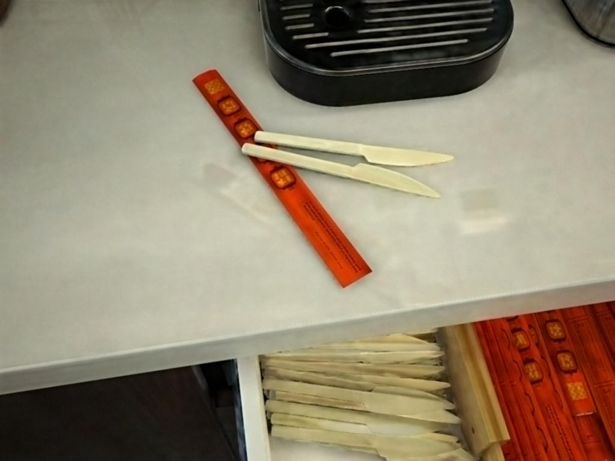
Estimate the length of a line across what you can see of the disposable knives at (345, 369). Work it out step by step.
True size: about 13.9 cm
Opposite edges: (261, 366), (430, 374)
Size in the image = sqrt((430 - 261)^2 + (374 - 366)^2) = 169 px
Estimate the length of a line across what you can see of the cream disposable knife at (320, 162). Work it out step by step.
True size: about 14.2 cm
Opposite edges: (243, 144), (431, 188)
Size in the image = sqrt((431 - 243)^2 + (188 - 144)^2) = 193 px
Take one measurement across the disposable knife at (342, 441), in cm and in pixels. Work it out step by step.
True size: about 13.9 cm
Opposite edges: (271, 435), (447, 452)
Size in the image = sqrt((447 - 271)^2 + (452 - 435)^2) = 177 px
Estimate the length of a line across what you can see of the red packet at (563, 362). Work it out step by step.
True size: about 2.2 cm
Opposite edges: (553, 367), (577, 358)
Size in the image = sqrt((577 - 553)^2 + (367 - 358)^2) = 26 px
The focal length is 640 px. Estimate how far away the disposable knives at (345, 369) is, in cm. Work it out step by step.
Distance = focal length * true size / size in the image = 640 * 13.9 / 169 = 52.6 cm
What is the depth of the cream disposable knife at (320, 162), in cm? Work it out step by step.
Distance = focal length * true size / size in the image = 640 * 14.2 / 193 = 47.1 cm
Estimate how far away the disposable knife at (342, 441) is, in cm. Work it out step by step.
Distance = focal length * true size / size in the image = 640 * 13.9 / 177 = 50.3 cm
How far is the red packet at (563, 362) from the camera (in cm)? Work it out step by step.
Distance = focal length * true size / size in the image = 640 * 2.2 / 26 = 54.2 cm
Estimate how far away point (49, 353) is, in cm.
40.1
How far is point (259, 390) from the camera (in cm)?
46.0
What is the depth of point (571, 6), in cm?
55.5
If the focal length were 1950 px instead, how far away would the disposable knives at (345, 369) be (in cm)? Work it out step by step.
Distance = focal length * true size / size in the image = 1950 * 13.9 / 169 = 160.4 cm
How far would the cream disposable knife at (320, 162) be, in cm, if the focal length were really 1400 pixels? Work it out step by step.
Distance = focal length * true size / size in the image = 1400 * 14.2 / 193 = 103.0 cm
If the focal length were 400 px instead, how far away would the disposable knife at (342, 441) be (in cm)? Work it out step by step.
Distance = focal length * true size / size in the image = 400 * 13.9 / 177 = 31.4 cm
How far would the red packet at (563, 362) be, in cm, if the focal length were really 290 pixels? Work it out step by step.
Distance = focal length * true size / size in the image = 290 * 2.2 / 26 = 24.5 cm
